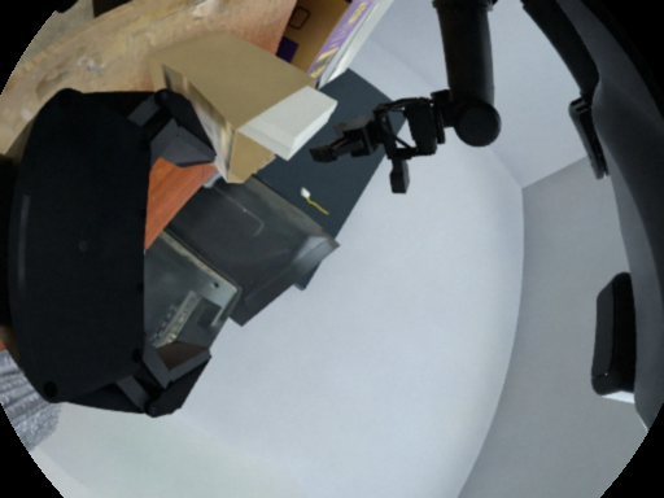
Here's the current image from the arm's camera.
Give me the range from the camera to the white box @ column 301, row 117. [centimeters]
20.5 cm

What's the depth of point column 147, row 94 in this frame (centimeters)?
7.2 cm

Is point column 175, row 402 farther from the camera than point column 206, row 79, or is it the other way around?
Point column 206, row 79

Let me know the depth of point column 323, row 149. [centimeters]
40.2 cm

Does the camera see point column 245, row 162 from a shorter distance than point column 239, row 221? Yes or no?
Yes

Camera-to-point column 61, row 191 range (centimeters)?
3.4 cm

